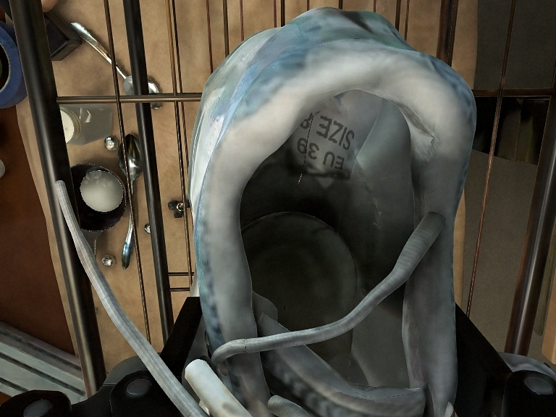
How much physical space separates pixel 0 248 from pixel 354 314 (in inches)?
25.08

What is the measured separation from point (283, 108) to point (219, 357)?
0.205 ft

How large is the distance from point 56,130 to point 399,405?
213mm

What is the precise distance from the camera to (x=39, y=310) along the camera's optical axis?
0.60 meters

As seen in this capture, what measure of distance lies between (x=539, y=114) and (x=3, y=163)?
74.3 cm

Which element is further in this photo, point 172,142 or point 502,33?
point 502,33

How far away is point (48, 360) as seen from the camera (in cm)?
59.2

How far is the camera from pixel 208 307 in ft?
0.35

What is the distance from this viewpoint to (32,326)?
0.61 meters

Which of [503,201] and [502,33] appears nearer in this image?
[502,33]

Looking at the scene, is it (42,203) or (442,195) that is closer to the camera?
(442,195)

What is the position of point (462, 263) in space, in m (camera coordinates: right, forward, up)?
(0.276, 0.601, -0.082)

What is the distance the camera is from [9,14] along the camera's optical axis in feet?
1.49

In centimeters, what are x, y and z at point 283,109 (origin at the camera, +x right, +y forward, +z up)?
(0.1, 7.6, 1.9)

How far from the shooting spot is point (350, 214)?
0.15 metres

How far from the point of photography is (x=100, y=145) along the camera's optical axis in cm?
53.5

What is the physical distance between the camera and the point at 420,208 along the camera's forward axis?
108 mm
